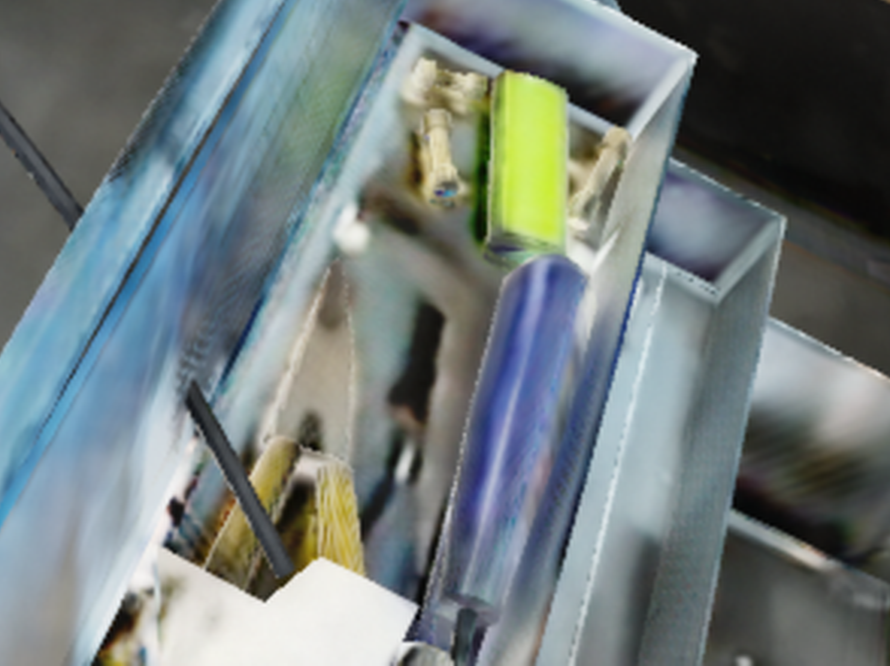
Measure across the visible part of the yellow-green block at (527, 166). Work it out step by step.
Actual size ~ 2.8 cm
Endpoints: (491, 166), (569, 166)
Apparent size = 569 - 491 = 78 px
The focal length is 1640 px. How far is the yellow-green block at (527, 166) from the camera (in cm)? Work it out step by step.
Distance = focal length * actual size / apparent size = 1640 * 2.8 / 78 = 58.9 cm
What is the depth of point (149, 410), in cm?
36.4
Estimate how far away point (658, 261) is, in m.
0.64
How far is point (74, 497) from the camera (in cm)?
32.0
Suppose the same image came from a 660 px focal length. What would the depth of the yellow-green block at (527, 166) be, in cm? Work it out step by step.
Distance = focal length * actual size / apparent size = 660 * 2.8 / 78 = 23.7 cm
